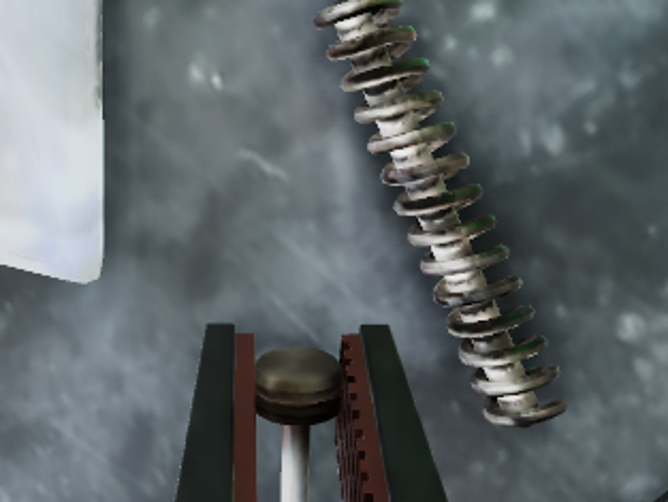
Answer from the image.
Operator: From where this photo was taken, how far away is the point at 660,464 in m?
Robot: 0.212
Operator: i need the depth for the coil spring @ 353,9
Answer in m.
Robot: 0.183
Operator: Looking at this photo, what's the depth of the point at 20,323 in m?
Robot: 0.197
Operator: Of the point at 208,436 and the point at 252,268, which has the smaller depth?
Robot: point at 208,436
Operator: i need the depth for the point at 451,244
Answer in m.
Robot: 0.192
